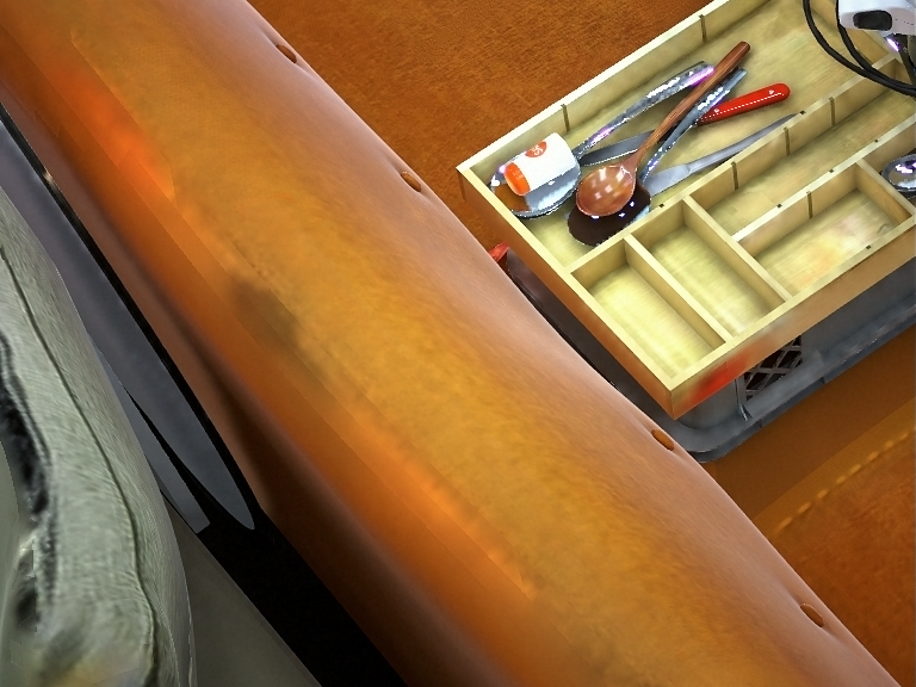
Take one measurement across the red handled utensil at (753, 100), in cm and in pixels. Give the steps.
Actual span ≈ 8.2 cm
Edges: (700, 118), (789, 89)
Apparent span = √((789 − 700)² + (118 − 89)²) = 94 px
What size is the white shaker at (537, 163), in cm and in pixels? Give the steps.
Actual span ≈ 6.0 cm
Edges: (507, 181), (568, 147)
Apparent span = √((568 − 507)² + (181 − 147)²) = 70 px
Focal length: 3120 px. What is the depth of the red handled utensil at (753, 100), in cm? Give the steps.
Depth = focal length × actual span / apparent span = 3120 × 8.2 / 94 = 272.2 cm
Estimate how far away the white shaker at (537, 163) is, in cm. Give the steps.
Depth = focal length × actual span / apparent span = 3120 × 6.0 / 70 = 267.4 cm
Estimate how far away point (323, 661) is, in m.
3.041
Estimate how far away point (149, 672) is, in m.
1.958
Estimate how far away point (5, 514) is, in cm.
202.5
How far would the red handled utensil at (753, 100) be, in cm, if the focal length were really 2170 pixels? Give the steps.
Depth = focal length × actual span / apparent span = 2170 × 8.2 / 94 = 189.3 cm
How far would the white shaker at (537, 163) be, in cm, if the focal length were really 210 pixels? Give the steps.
Depth = focal length × actual span / apparent span = 210 × 6.0 / 70 = 18.0 cm
